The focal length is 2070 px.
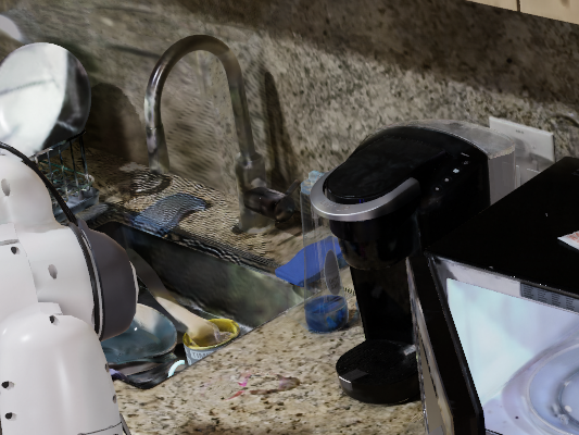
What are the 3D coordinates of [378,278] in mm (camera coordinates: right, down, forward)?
(121, 83, 2802)

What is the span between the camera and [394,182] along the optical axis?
8.666ft

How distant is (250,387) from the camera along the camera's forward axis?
9.285 feet

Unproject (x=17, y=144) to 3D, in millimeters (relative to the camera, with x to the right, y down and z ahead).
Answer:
(-451, -122, 3436)

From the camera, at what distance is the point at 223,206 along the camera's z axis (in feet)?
11.09

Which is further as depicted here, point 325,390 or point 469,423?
point 325,390

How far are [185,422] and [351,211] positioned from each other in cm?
38.7

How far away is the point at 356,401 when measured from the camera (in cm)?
276.1

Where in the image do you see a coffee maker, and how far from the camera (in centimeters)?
(506, 165), 273.4 centimeters

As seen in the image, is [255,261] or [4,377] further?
[255,261]

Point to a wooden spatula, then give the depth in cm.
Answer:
[193,327], 311.8 cm

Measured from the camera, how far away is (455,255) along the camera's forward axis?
246.9cm

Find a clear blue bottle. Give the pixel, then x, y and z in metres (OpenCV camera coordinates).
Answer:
[322, 308], at (0.046, 0.128, 2.924)

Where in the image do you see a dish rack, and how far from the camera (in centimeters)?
(77,197), 347.1 centimeters

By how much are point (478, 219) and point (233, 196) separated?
92.2 cm

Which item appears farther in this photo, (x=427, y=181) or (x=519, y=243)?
(x=427, y=181)

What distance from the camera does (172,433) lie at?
2745mm

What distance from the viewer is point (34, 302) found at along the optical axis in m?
1.94

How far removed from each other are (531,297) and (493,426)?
22.3cm

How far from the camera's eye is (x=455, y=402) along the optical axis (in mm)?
2167

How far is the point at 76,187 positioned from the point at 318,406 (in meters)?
0.85
